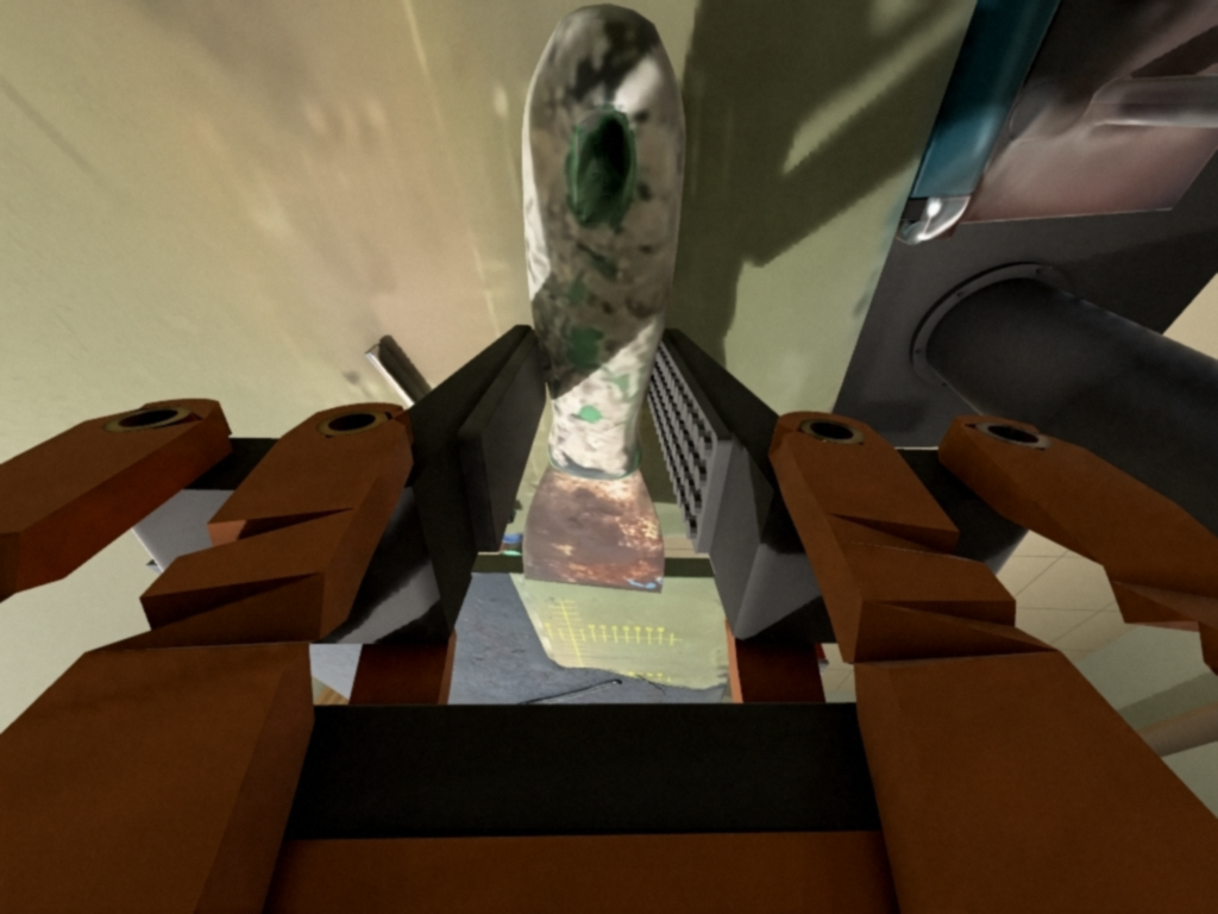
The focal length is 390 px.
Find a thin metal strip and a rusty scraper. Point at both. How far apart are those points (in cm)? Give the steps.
Thin metal strip: pixel (402, 388), depth ≈ 17.9 cm
Rusty scraper: pixel (614, 308), depth ≈ 8.3 cm
Offset across the image ≈ 9.5 cm
Depth offset = 17.9 - 8.3 = 9.6 cm
Straight-line distance = √(offset across the image² + depth offset²) = √(9.5² + 9.6²) = 13.5 cm
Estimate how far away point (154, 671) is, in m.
0.017
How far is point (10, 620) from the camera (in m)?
0.960
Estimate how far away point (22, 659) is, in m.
0.977
